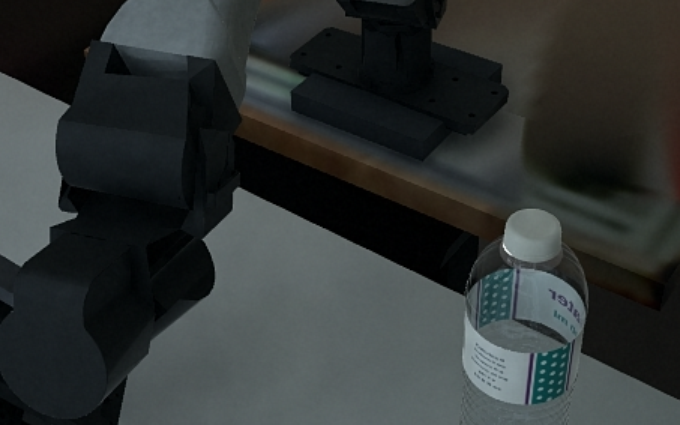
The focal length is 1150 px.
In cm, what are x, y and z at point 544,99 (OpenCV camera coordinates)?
(18.7, -10.3, 105.5)

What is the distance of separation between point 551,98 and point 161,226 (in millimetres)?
591

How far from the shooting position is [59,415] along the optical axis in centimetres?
52.1

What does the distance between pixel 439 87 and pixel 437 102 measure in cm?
2.3

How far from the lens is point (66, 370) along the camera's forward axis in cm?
51.0

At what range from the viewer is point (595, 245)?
0.905 metres

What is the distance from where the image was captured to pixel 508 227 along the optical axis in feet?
1.897

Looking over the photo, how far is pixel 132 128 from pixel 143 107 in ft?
0.041

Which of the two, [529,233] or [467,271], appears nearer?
[529,233]

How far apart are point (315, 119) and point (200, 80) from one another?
49.6 centimetres

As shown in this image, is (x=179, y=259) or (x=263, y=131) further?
(x=263, y=131)

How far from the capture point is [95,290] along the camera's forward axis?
1.645 feet

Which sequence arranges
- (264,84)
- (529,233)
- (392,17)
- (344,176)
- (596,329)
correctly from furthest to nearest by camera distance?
(596,329), (264,84), (344,176), (392,17), (529,233)

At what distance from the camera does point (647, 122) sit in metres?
1.025

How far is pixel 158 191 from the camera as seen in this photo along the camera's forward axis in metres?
0.540

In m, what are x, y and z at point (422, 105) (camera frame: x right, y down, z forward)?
(0.072, -0.093, 1.005)

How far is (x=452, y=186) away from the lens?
964 millimetres

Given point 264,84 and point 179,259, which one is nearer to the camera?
point 179,259

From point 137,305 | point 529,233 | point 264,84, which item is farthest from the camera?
point 264,84

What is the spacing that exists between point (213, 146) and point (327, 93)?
498 millimetres

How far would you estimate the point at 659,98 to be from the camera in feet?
3.451

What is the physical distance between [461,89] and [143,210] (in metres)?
0.516

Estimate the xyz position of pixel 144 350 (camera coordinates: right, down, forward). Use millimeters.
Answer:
(-92, 65, 544)
